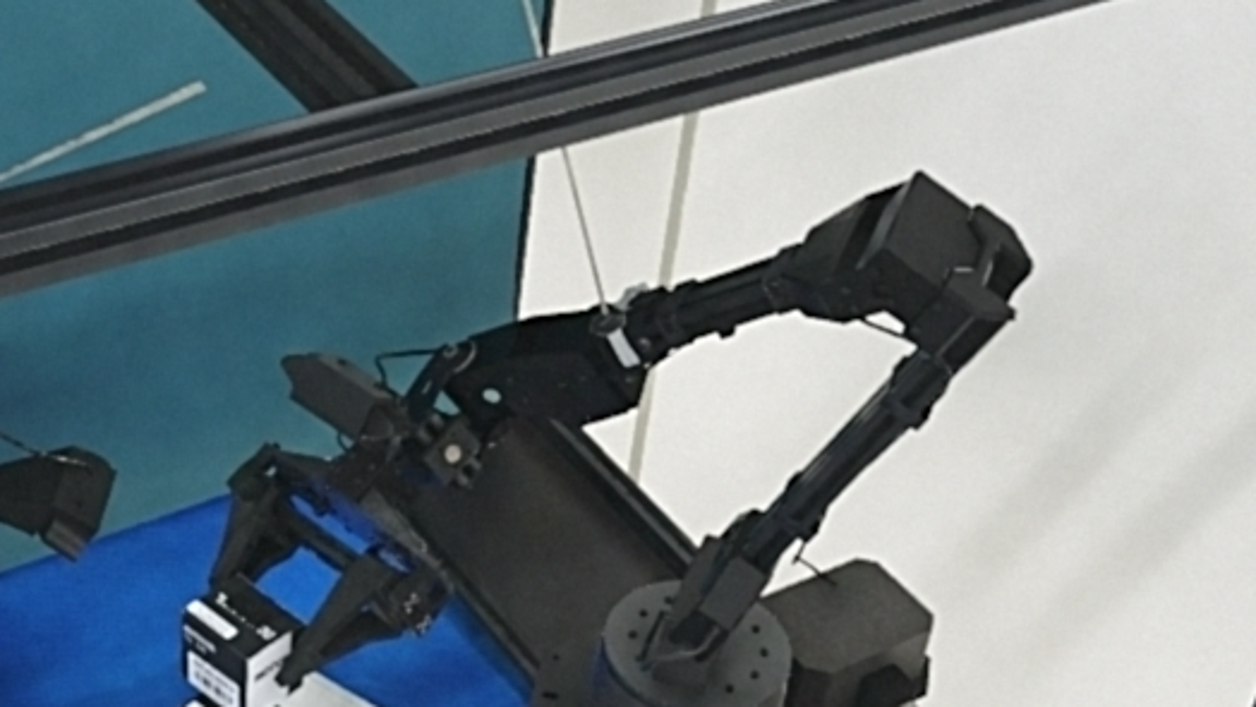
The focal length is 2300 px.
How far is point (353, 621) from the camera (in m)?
1.380
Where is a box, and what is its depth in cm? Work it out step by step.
Location: (224, 641)
Endpoints: (188, 606), (296, 689)
Span in pixels = √((296 − 188)² + (689 − 606)²) = 136 px
Actual span ≈ 8.5 cm
Distance = focal length × actual span ÷ span in pixels = 2300 × 8.5 ÷ 136 = 143.8 cm
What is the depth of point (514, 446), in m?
1.818
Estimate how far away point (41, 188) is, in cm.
58.9
